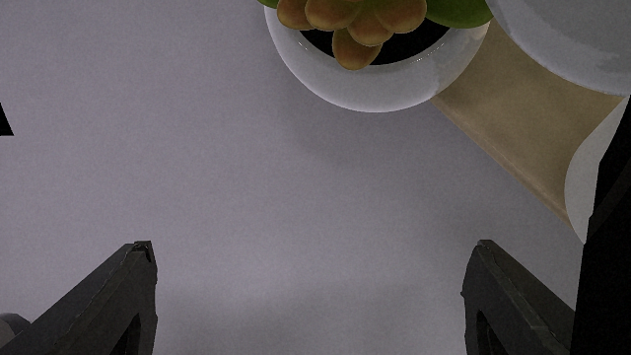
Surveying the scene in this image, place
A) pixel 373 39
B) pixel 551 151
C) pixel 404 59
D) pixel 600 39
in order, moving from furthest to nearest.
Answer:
pixel 551 151 → pixel 404 59 → pixel 373 39 → pixel 600 39

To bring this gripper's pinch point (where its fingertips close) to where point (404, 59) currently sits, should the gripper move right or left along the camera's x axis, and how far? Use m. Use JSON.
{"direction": "right", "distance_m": 0.023}

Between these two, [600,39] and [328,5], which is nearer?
[600,39]

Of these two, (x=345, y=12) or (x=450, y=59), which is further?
(x=450, y=59)

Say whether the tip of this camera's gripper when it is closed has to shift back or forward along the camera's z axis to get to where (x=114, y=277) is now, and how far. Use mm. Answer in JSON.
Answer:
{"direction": "back", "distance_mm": 17}

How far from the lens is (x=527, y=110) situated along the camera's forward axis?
0.550ft

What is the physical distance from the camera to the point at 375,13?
0.116m

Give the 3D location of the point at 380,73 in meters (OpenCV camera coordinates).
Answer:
(0.016, -0.026, 0.135)

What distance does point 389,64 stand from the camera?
135mm

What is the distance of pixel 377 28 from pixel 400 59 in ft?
0.084

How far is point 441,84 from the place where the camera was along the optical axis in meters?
0.145

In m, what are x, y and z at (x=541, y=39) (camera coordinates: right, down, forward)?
(0.040, -0.024, 0.095)

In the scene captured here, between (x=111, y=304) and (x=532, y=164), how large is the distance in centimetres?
12.8

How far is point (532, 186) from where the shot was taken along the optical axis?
0.550 ft

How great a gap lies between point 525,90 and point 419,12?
73 millimetres

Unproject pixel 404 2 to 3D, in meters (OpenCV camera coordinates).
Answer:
(0.019, -0.037, 0.113)

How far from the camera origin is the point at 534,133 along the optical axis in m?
0.167

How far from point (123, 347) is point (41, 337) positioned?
2.6cm

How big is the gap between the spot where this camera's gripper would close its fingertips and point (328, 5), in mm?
55

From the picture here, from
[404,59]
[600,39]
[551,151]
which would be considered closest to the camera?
[600,39]

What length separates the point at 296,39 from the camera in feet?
0.454

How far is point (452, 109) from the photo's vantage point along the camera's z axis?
169 mm

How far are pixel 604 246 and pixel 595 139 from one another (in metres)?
0.136

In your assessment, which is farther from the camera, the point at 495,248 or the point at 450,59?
the point at 450,59

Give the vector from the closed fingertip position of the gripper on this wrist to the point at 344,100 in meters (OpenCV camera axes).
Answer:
(0.009, -0.039, 0.036)

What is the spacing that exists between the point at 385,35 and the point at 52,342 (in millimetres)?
83

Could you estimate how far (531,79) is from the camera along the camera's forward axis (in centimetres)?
16.9
